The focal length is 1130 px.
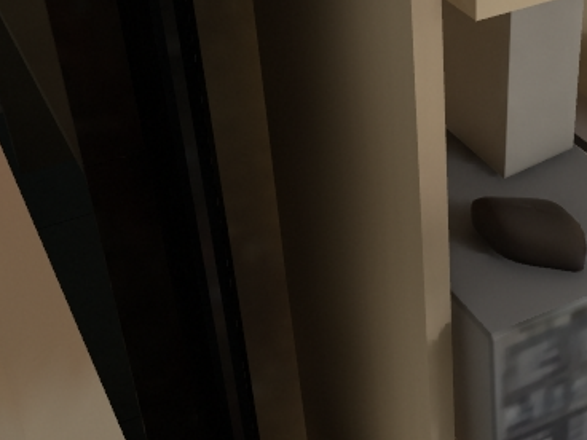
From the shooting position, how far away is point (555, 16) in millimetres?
781

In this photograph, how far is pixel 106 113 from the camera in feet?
5.70

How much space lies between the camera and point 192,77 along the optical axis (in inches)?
35.66

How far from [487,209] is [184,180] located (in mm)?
393

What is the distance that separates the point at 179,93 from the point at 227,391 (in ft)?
1.16

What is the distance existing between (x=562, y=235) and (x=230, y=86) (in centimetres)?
29.7

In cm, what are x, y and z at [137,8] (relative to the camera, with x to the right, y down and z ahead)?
(-20.9, -28.4, 152.3)

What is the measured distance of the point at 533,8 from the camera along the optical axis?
76.6 cm

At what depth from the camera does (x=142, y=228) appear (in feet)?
6.13

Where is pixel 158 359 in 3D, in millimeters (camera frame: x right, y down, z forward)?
(-241, 250, 2024)

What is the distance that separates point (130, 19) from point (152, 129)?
0.17 metres

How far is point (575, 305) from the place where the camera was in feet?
2.31

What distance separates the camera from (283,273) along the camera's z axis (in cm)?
99.7

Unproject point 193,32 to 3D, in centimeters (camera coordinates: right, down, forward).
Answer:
(-7.6, -14.2, 85.7)

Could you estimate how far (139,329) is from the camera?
197.3 centimetres

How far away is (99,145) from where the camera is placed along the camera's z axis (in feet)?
5.78
